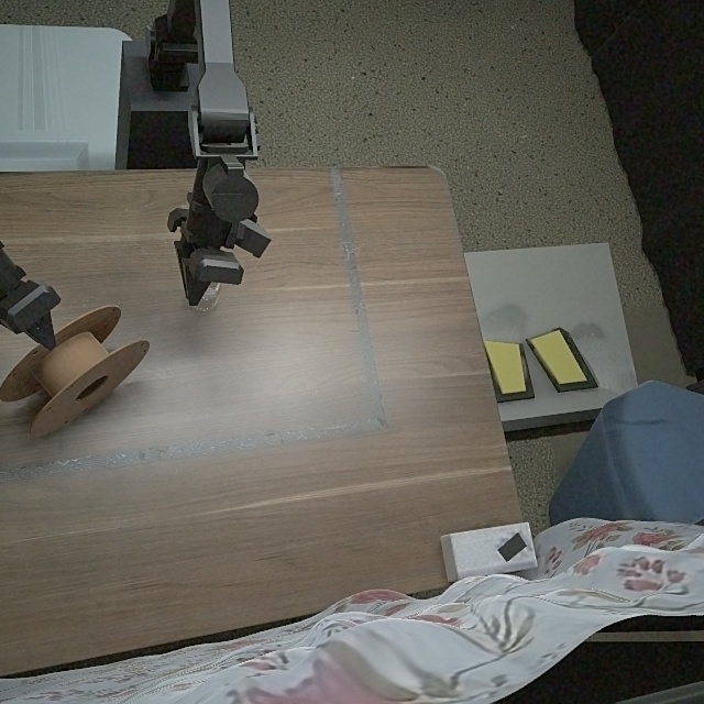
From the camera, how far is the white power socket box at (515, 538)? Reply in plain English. The white power socket box at (515, 538) appears at a camera distance of 1.33m.
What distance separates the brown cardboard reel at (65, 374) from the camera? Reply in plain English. The range from the camera to the brown cardboard reel at (65, 374) is 1.12m.
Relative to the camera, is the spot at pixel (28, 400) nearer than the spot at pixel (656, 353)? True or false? true
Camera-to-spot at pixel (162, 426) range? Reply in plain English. The z-distance from the camera to the spot at pixel (162, 426) is 1.28m.
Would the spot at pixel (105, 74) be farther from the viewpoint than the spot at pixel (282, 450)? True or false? true
